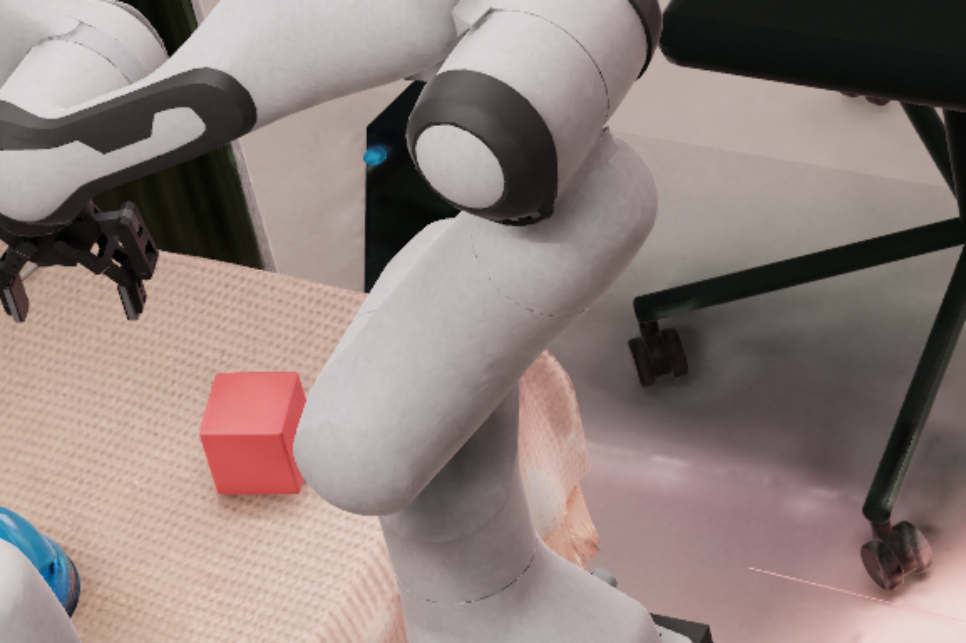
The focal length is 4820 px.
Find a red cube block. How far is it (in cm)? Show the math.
Position in the image: (262, 456)
Endpoints: (252, 371), (252, 493)
Apparent size = 493 - 371 = 122 px
Actual size: about 10.0 cm
Distance from the camera = focal length * actual size / apparent size = 4820 * 10.0 / 122 = 395.1 cm
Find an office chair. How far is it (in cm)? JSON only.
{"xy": [876, 41], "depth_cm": 451.9}
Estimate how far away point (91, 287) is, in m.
4.17
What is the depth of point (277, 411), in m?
3.89
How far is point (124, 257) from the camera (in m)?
3.65
